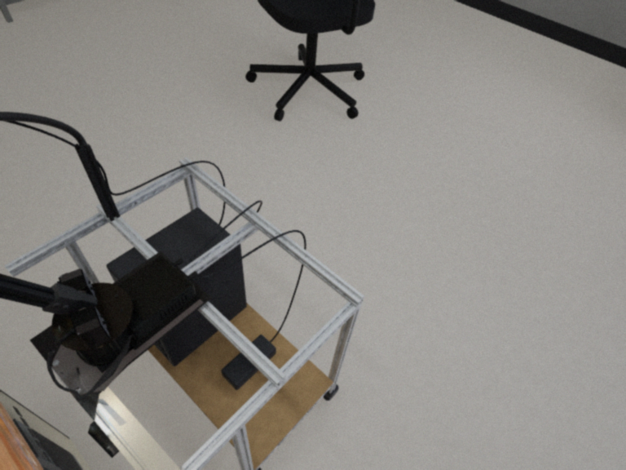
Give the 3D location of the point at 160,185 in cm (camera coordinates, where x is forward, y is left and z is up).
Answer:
(96.8, 34.8, 11.3)

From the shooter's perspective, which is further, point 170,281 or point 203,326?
point 203,326

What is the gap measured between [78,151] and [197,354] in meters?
0.606

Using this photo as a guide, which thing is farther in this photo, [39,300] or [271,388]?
[271,388]

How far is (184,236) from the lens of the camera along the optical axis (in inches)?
38.69

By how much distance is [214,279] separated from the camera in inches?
38.88

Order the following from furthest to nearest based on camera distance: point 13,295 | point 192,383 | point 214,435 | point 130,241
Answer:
point 192,383
point 130,241
point 214,435
point 13,295

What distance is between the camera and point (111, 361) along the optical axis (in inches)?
25.96

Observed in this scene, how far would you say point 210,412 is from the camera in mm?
1028

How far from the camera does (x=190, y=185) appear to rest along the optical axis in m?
1.043

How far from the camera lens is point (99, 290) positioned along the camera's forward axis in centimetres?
65.4

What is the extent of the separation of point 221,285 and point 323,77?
4.736 feet

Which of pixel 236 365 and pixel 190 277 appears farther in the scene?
pixel 236 365

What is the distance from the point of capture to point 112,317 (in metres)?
0.628

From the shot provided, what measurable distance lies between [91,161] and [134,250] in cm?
25.0

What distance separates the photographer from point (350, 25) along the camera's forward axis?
1.730 meters

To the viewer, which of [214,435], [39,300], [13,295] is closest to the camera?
[13,295]

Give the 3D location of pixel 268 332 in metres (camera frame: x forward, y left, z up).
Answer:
(1.171, 0.123, -0.269)

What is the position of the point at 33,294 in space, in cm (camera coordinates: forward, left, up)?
(52.2, 34.5, -7.3)

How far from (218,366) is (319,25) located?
1.384 metres

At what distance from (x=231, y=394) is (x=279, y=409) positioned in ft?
0.407

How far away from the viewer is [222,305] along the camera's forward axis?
109.0 cm

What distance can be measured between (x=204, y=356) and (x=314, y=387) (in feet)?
0.976
